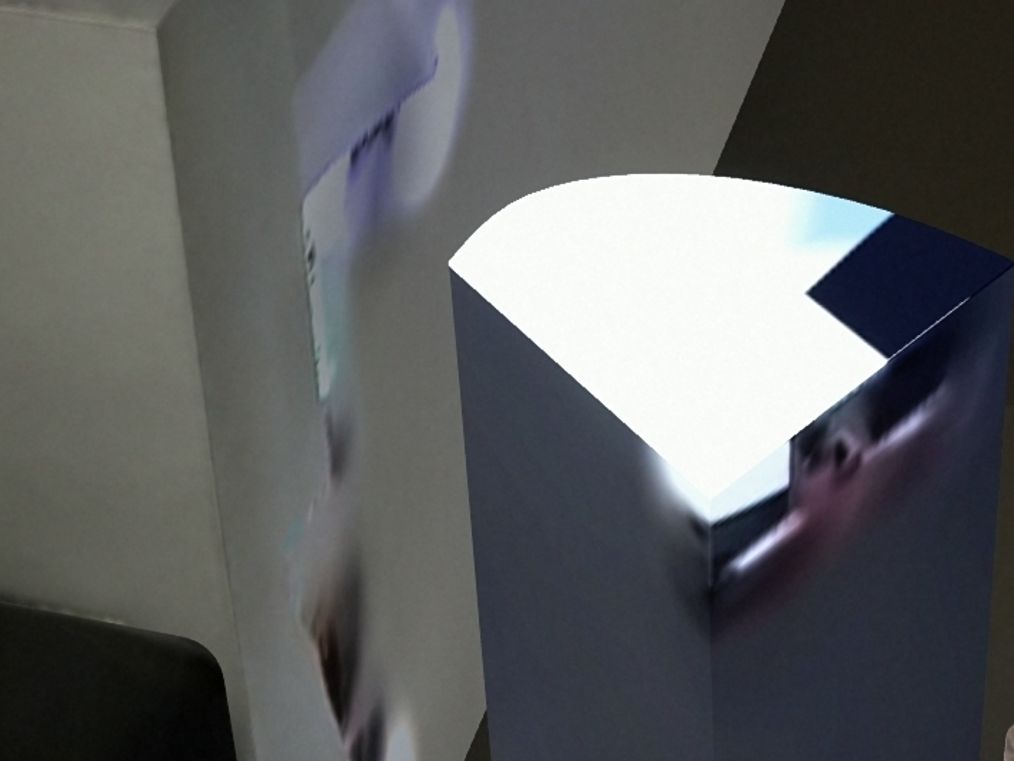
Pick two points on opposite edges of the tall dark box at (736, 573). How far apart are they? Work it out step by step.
Real size ≈ 27.1 cm
Edge pixels: (473, 555), (990, 592)
Size in pixels = √((990 - 473)² + (592 - 555)²) = 518 px
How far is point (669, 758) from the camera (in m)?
1.410
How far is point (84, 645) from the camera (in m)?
1.453
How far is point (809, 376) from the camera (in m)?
1.315
